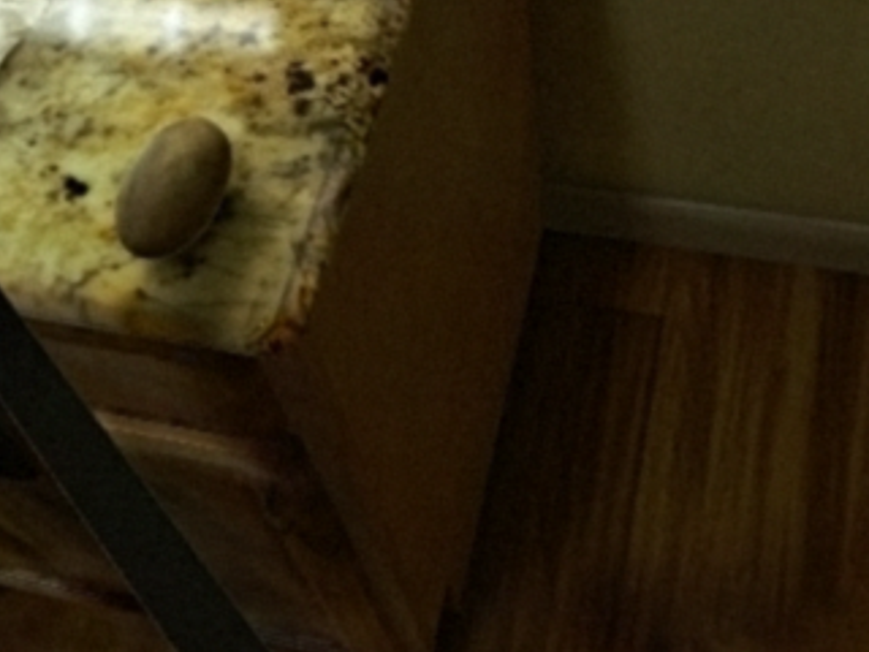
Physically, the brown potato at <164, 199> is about 3.2 inches in length.
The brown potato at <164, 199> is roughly 2.0 inches across.
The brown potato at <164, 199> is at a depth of 27.0 inches.
